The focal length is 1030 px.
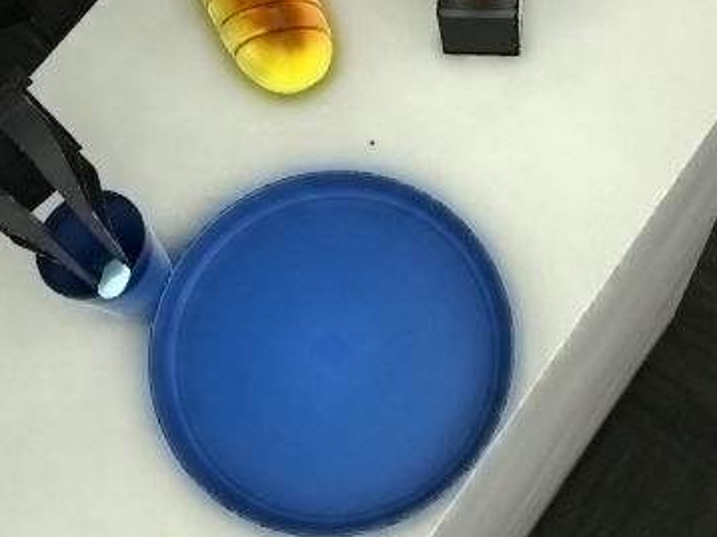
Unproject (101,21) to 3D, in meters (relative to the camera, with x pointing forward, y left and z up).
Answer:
(0.819, 0.209, 0.201)

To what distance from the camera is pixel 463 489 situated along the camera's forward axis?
26.30 inches

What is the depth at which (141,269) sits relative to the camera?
0.665m

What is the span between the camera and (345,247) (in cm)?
72.1

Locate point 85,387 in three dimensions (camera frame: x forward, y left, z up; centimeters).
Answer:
(72.6, 19.0, -8.2)

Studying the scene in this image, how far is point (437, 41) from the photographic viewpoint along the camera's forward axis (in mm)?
764

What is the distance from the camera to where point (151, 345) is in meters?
0.704

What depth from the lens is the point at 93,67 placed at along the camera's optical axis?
80.7cm

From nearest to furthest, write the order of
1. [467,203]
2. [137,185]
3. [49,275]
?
[49,275], [467,203], [137,185]

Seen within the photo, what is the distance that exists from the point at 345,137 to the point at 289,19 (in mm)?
98

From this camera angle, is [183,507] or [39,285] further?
[39,285]

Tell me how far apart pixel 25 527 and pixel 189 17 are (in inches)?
15.57

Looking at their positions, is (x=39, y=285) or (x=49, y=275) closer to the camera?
(x=49, y=275)

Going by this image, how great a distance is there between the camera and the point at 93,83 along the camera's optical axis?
80.2cm

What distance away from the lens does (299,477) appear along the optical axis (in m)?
0.679

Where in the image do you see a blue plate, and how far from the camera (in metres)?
(351, 387), 0.691 metres

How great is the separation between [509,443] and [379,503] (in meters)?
0.124

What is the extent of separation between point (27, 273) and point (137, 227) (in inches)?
4.11
